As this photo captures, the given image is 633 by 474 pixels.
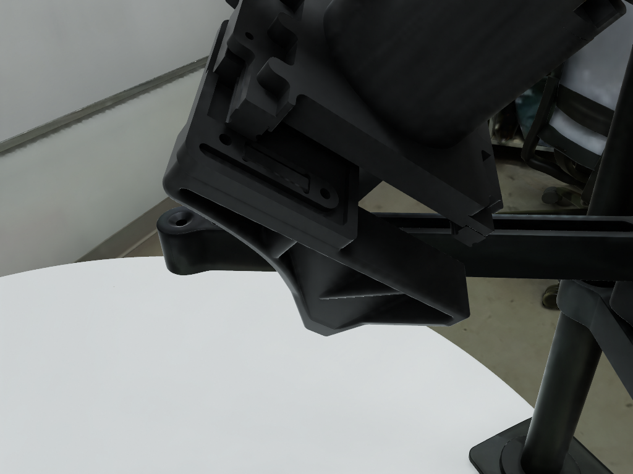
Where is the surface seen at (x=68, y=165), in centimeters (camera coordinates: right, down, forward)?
(-77.3, -22.3, 166.6)

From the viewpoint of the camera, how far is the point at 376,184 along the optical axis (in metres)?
0.25

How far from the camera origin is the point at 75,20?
5.146 ft

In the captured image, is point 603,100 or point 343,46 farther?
point 603,100

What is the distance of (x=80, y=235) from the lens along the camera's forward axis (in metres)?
1.76

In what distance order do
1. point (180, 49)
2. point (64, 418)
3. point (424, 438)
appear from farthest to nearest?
point (180, 49)
point (64, 418)
point (424, 438)

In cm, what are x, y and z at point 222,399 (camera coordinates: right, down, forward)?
(-8.3, 14.4, 47.3)

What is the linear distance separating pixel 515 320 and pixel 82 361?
1324 millimetres

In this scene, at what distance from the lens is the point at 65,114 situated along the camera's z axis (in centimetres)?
160.4

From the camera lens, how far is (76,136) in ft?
5.47

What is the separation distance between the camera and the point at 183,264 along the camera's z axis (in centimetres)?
25.8

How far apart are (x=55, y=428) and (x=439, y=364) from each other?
0.34 metres

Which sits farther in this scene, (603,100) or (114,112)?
(114,112)

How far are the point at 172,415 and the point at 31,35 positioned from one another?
1.39m

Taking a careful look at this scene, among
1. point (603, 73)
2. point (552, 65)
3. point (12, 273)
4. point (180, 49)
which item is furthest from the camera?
point (180, 49)

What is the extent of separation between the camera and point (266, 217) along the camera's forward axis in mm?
134

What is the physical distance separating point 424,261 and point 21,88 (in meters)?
1.61

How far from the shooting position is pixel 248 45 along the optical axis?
13.3cm

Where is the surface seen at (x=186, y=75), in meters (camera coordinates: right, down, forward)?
(-0.500, -0.621, 2.049)

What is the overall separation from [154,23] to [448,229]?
1.86 meters

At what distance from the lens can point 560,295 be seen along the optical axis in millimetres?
306

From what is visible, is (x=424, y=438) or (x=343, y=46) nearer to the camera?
(x=343, y=46)

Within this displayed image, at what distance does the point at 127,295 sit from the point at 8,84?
113.3cm
